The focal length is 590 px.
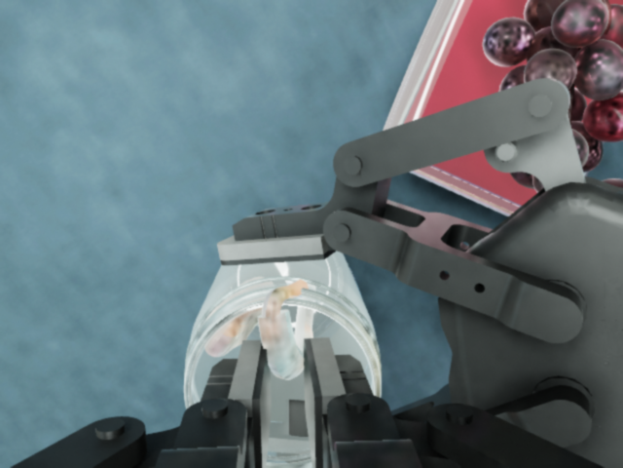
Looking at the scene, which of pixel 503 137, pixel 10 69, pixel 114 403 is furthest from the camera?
pixel 114 403

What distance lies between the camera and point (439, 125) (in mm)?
145

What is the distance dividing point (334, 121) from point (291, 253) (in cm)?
10.1

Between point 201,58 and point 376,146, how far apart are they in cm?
12.5

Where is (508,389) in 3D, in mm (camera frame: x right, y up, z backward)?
(52, -41, -155)

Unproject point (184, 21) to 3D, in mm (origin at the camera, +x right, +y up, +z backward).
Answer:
(-53, 88, -245)

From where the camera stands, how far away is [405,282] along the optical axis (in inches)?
6.04

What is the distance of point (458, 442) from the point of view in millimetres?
102

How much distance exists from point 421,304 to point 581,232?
13.8 centimetres

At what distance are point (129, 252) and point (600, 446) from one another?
19.5 centimetres

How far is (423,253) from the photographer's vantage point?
0.490 feet

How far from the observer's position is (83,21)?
0.798 feet

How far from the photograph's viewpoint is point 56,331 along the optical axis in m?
0.267

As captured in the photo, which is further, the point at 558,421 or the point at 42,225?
the point at 42,225

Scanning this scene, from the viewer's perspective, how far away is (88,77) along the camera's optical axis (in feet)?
0.811

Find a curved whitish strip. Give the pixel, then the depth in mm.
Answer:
(279, 322), 147 mm

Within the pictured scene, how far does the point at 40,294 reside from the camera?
26.3 centimetres

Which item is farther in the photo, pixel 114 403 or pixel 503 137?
pixel 114 403
